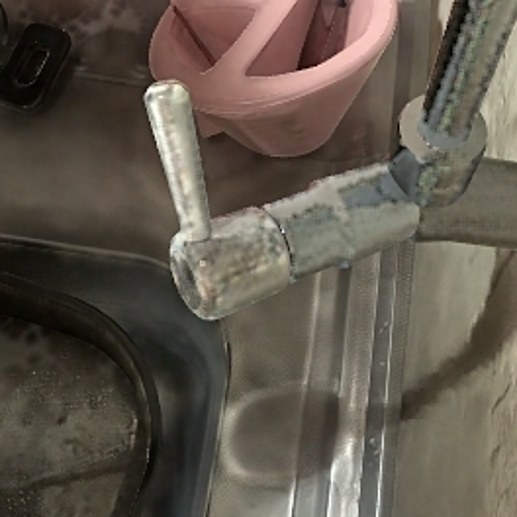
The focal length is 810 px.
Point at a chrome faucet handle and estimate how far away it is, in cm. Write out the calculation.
Pixel: (245, 265)
Edges: (151, 84), (249, 305)
Size in the image = √((249 − 151)² + (305 − 84)²) = 242 px
Real size ≈ 5.9 cm
Depth = focal length × real size ÷ size in the image = 810 × 5.9 ÷ 242 = 19.7 cm
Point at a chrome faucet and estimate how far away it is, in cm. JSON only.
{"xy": [365, 208], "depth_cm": 21.1}
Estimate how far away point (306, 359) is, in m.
0.54
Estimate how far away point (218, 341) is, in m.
0.56
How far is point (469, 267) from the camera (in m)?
0.41
